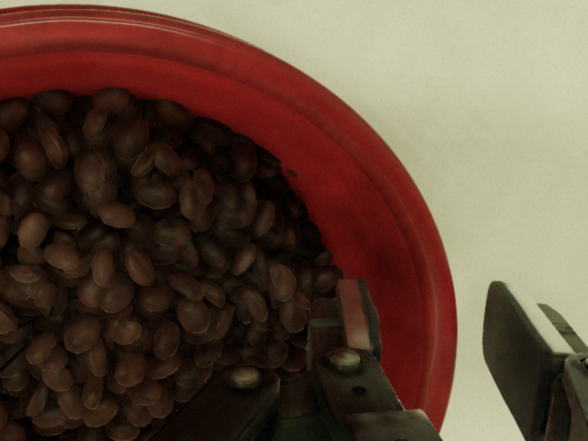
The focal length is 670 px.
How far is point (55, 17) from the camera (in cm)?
11.6
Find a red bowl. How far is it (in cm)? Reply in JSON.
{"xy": [388, 224], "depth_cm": 15.4}
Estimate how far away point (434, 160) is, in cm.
22.2
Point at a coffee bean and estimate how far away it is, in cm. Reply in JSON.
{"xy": [130, 138], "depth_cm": 15.5}
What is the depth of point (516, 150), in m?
0.23
